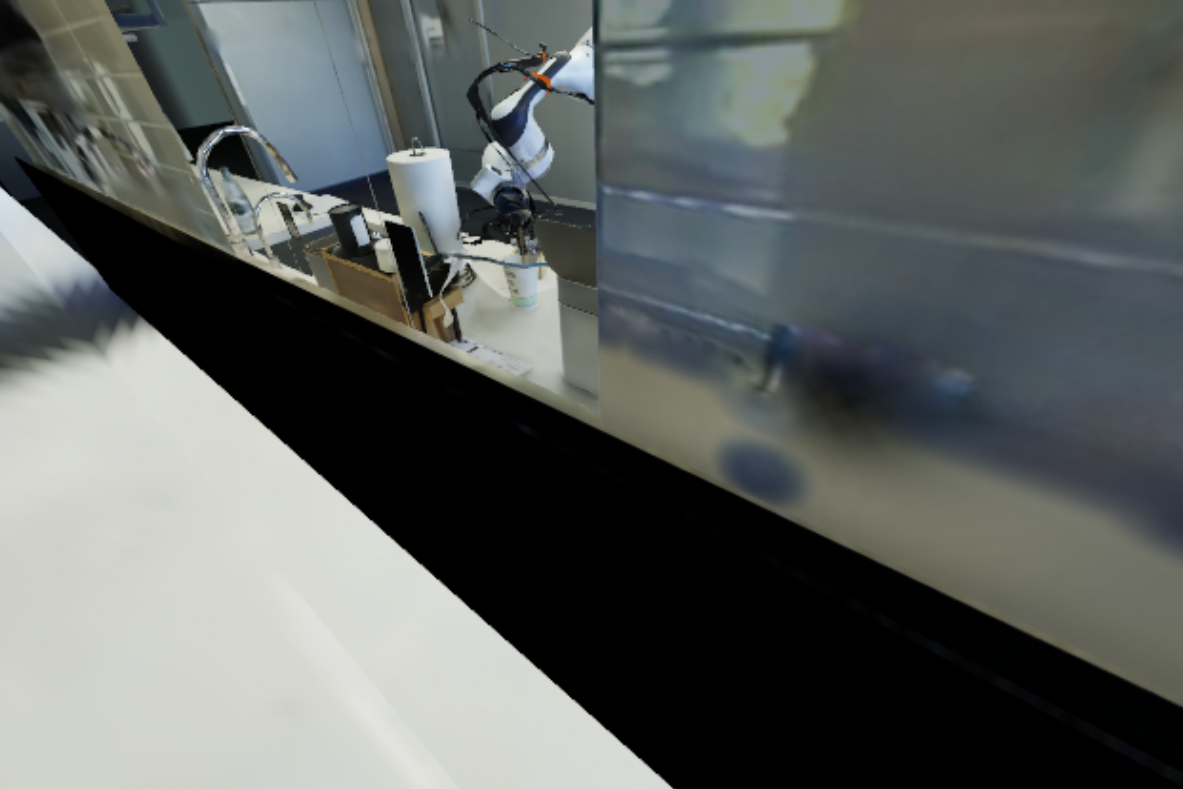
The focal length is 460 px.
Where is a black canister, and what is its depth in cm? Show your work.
Position in the image: (357, 229)
Edges: (351, 202), (357, 257)
Size in pixels = √((357 − 351)² + (257 − 202)²) = 55 px
Actual size ≈ 11.2 cm
Depth = focal length × actual size ÷ size in pixels = 460 × 11.2 ÷ 55 = 93.7 cm
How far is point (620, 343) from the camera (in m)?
0.517
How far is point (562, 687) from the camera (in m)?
1.195
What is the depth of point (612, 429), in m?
0.608
